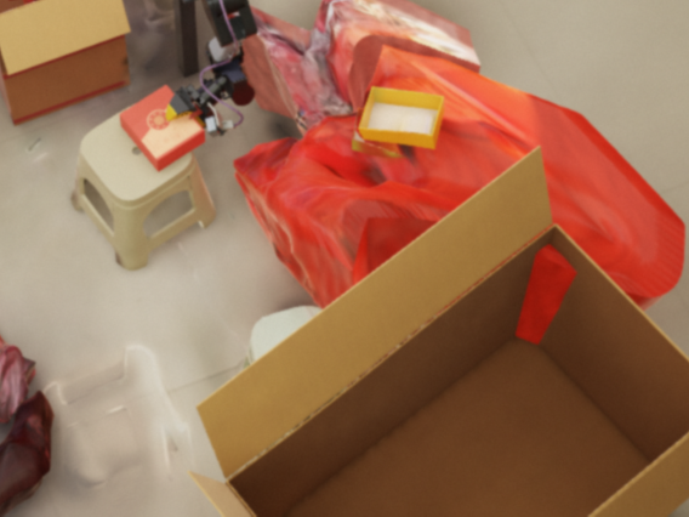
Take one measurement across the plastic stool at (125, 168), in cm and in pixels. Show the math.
Actual span ≈ 34.5 cm
Edges: (98, 125), (170, 238)
Span in pixels = √((170 − 98)² + (238 − 125)²) = 134 px
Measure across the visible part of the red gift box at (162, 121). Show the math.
Actual span ≈ 17.3 cm
Edges: (146, 96), (184, 155)
Span in pixels = √((184 − 146)² + (155 − 96)²) = 70 px
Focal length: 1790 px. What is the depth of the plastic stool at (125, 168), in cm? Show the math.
Depth = focal length × actual span ÷ span in pixels = 1790 × 34.5 ÷ 134 = 460.9 cm
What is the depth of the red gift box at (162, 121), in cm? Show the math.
Depth = focal length × actual span ÷ span in pixels = 1790 × 17.3 ÷ 70 = 442.4 cm
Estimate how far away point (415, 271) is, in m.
3.661
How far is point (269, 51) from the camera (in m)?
4.328
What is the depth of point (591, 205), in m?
4.000
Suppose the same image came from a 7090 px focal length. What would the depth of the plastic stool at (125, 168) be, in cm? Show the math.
Depth = focal length × actual span ÷ span in pixels = 7090 × 34.5 ÷ 134 = 1825.4 cm
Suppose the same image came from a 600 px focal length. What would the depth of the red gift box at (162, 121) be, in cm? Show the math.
Depth = focal length × actual span ÷ span in pixels = 600 × 17.3 ÷ 70 = 148.3 cm
